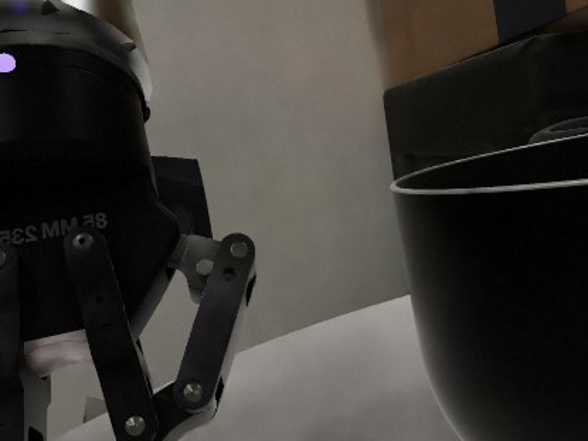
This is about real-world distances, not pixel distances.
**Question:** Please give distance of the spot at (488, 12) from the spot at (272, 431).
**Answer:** about 61.3 centimetres

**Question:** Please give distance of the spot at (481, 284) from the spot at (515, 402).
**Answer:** about 3.5 centimetres

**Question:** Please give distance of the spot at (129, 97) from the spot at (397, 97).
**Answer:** about 87.9 centimetres

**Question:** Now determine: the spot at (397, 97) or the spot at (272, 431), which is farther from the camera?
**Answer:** the spot at (397, 97)

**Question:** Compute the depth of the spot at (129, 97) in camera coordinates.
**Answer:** about 24.7 centimetres

